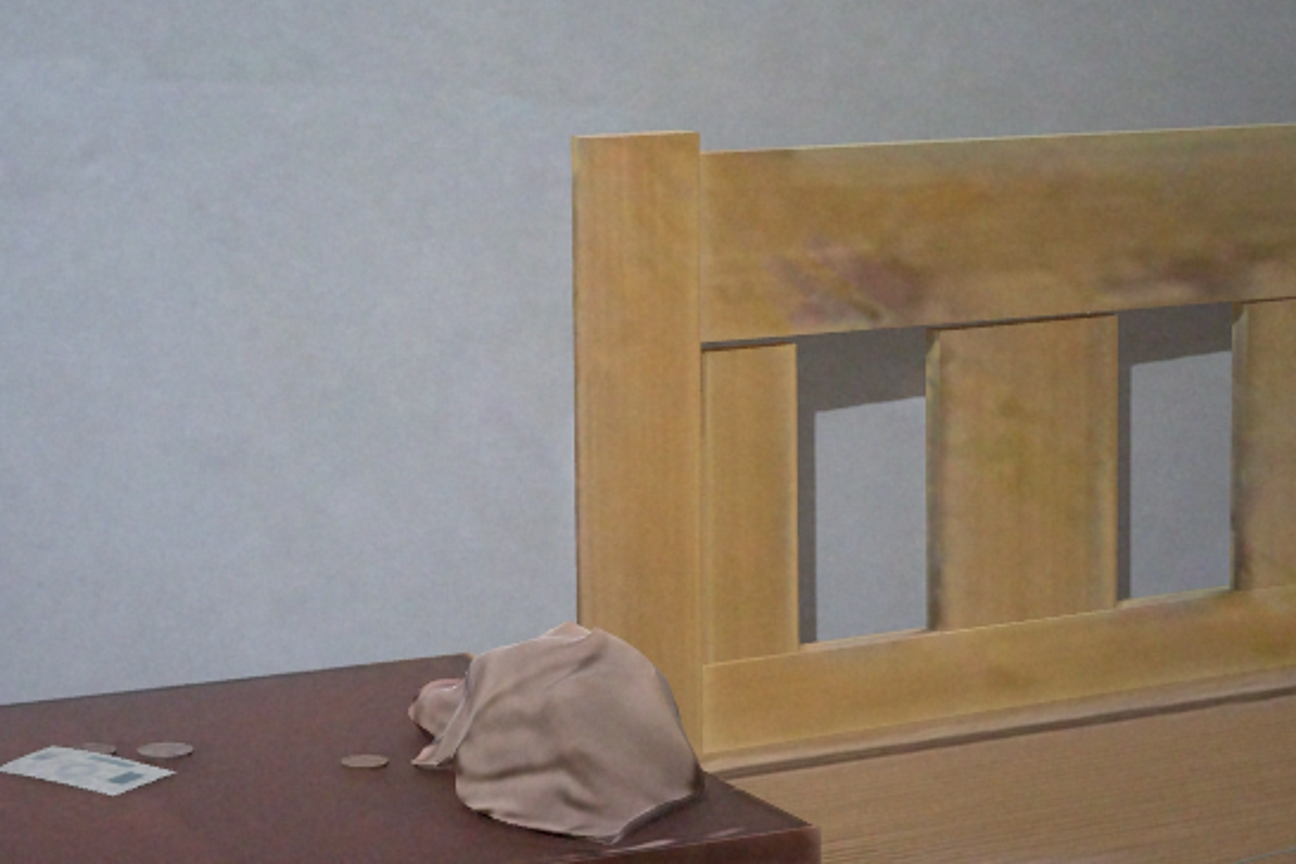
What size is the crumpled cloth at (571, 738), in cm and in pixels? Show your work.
Physical size ~ 9.2 cm
Endpoints: (456, 784), (673, 698)
Apparent size = sqrt((673 - 456)**2 + (784 - 698)**2) = 233 px
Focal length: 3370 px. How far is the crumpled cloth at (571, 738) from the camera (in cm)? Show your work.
Depth = focal length * physical size / apparent size = 3370 * 9.2 / 233 = 133.1 cm
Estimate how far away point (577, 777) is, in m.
1.295
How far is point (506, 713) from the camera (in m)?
1.328
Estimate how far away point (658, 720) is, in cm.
131.9
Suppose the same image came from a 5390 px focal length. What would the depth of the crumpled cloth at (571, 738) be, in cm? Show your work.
Depth = focal length * physical size / apparent size = 5390 * 9.2 / 233 = 212.8 cm
